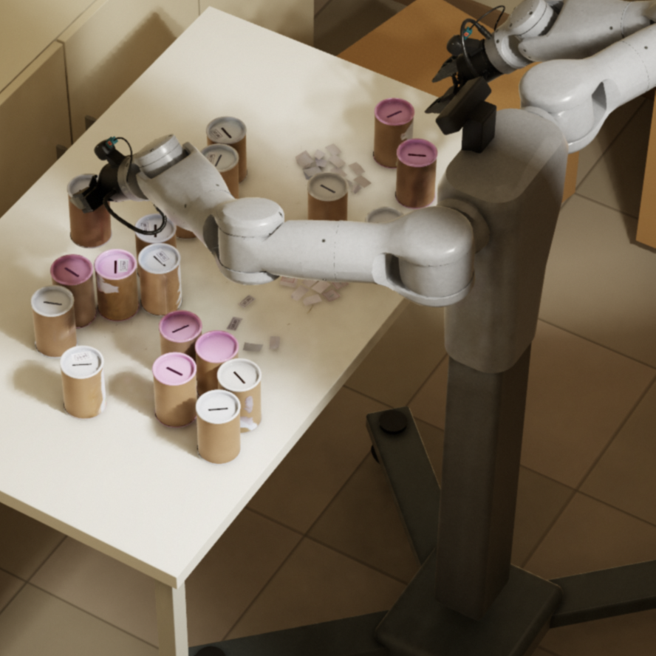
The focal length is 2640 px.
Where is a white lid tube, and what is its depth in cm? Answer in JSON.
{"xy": [159, 292], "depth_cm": 448.6}
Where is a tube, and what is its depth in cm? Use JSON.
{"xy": [56, 341], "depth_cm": 443.5}
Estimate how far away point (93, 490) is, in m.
4.268
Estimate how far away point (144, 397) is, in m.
4.405
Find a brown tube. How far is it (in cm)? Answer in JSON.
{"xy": [178, 414], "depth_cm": 433.5}
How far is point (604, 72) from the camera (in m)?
4.150
